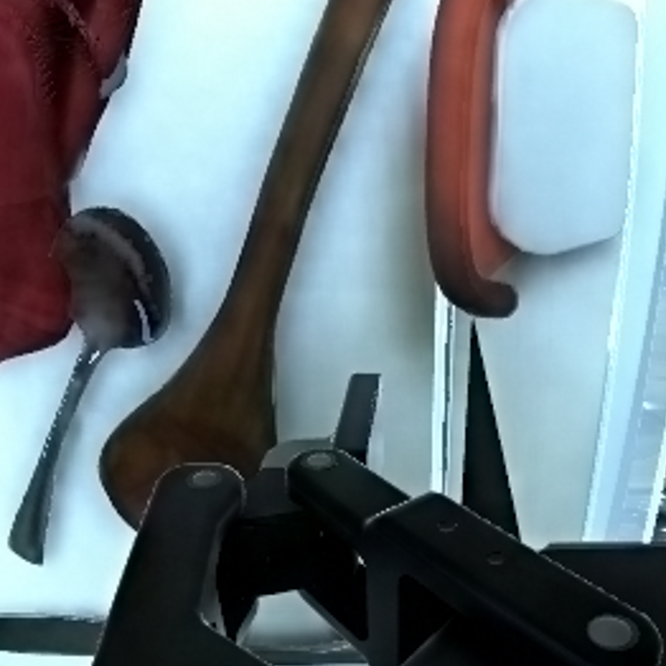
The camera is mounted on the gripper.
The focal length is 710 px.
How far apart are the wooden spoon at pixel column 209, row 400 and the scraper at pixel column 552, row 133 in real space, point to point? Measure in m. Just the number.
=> 0.128
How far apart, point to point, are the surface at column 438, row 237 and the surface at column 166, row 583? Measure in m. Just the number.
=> 0.087
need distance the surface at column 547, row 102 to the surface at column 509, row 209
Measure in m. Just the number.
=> 0.028
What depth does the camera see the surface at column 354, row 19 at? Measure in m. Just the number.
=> 0.173
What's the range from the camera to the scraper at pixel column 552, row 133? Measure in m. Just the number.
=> 0.161
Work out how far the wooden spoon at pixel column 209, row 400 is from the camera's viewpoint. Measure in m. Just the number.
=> 0.220
